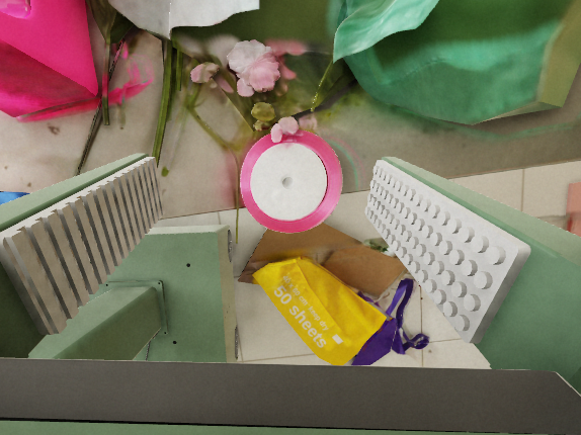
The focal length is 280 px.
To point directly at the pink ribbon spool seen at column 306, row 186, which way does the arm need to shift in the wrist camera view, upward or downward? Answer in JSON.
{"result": "down"}

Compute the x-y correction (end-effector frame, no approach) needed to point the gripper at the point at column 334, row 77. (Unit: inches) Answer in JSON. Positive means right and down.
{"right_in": 1.9, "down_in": -1.6}

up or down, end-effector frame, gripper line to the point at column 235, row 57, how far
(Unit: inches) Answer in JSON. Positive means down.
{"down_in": -2.1}

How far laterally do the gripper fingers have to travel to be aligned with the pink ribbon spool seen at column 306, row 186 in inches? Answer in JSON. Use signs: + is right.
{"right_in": 1.2}

